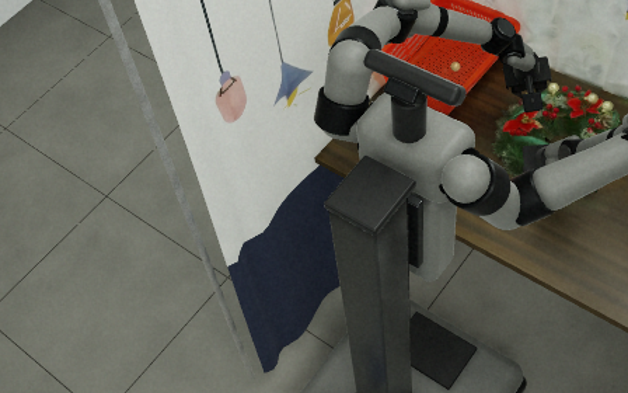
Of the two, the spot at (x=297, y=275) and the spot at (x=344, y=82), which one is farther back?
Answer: The spot at (x=297, y=275).
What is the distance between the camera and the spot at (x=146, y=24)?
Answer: About 4.6 feet.
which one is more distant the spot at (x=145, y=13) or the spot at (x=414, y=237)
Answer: The spot at (x=414, y=237).
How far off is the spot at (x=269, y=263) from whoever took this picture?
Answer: About 7.3 feet.
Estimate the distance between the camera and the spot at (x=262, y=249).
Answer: About 7.0 feet.
